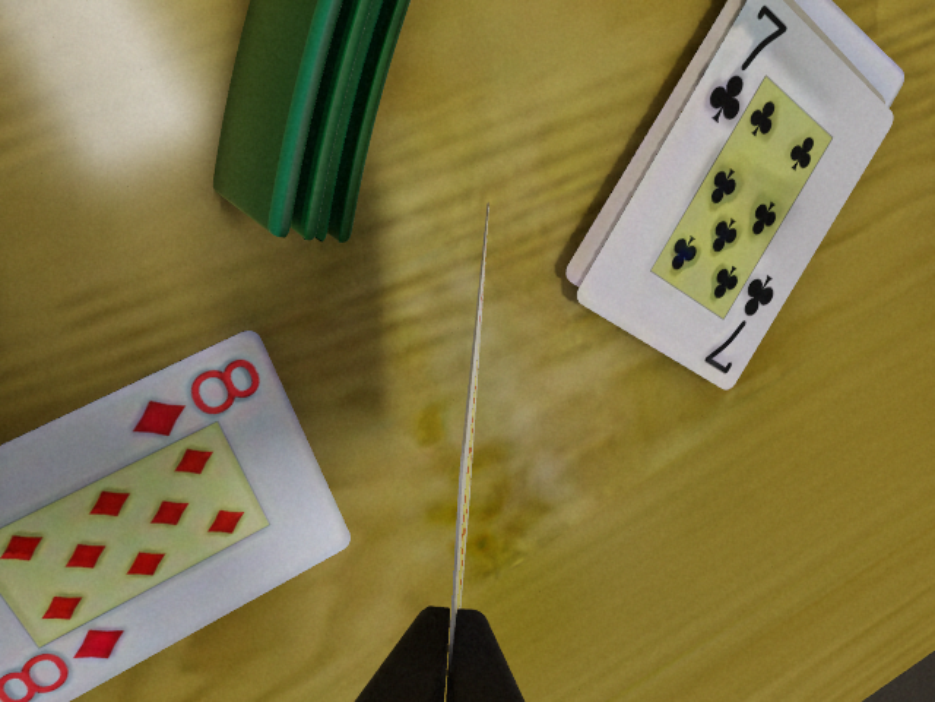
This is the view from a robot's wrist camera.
For alignment with the green curved card rack at (303, 81), would you move the gripper left or right?
Answer: left
how far do the fingers have to go forward to get to the green curved card rack at (303, 81)
(in centimeters)
Answer: 6.5 cm
